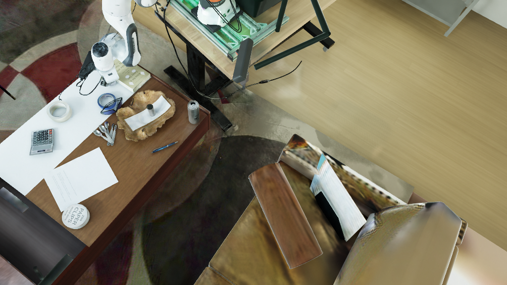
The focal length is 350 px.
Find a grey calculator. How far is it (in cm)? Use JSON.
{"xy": [42, 144], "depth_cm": 169.9}
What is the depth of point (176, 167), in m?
2.180
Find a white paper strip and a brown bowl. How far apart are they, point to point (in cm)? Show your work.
White paper strip: at (138, 120), depth ≈ 181.3 cm
Brown bowl: at (141, 134), depth ≈ 176.3 cm
Difference in the image plane ≈ 8.0 cm
Depth difference = 181.3 - 176.3 = 5.0 cm
Straight-line distance = √(difference in the image plane² + depth difference²) = √(8.0² + 5.0²) = 9.4 cm
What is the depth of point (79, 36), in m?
2.509
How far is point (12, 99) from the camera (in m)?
2.234
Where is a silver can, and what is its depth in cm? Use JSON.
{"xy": [194, 105], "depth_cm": 174.0}
